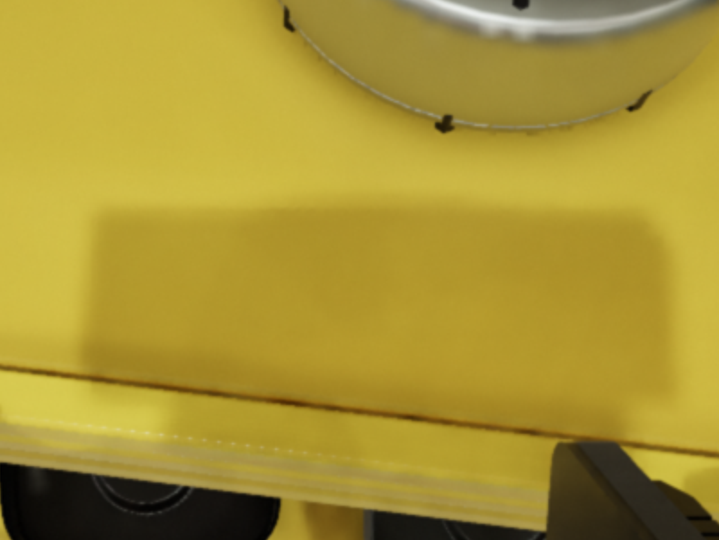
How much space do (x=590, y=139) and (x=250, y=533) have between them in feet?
1.317

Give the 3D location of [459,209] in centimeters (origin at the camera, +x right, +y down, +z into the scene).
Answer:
(1.8, -1.1, 20.8)

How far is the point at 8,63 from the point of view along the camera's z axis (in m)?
0.210

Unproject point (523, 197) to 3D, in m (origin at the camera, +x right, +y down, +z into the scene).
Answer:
(0.029, -0.013, 0.210)

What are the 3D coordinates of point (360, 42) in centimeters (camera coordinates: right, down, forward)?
(0.0, -3.9, 19.6)

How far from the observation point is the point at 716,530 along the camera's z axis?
132 mm

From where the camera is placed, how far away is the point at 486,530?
1.925 feet

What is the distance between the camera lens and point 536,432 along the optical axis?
199mm

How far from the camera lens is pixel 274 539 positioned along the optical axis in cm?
58.5

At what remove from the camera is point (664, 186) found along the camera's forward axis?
21.3 centimetres

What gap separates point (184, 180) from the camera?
20.5cm

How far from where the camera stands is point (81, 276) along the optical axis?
0.647 ft

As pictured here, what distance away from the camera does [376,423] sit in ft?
0.632
